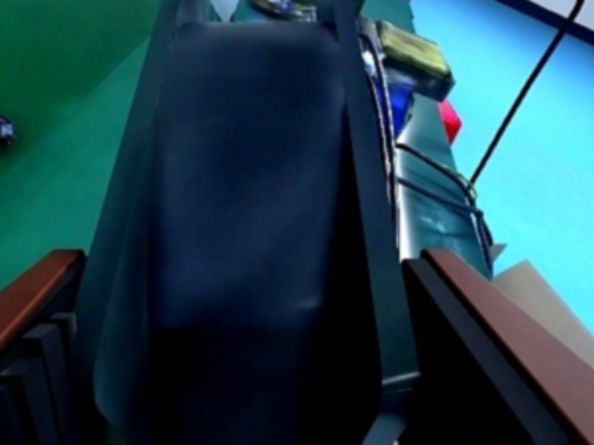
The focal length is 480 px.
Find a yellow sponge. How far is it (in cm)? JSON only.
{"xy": [430, 60], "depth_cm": 35.0}
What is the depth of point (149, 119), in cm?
7.6
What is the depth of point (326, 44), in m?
0.088
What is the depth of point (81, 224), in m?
0.271
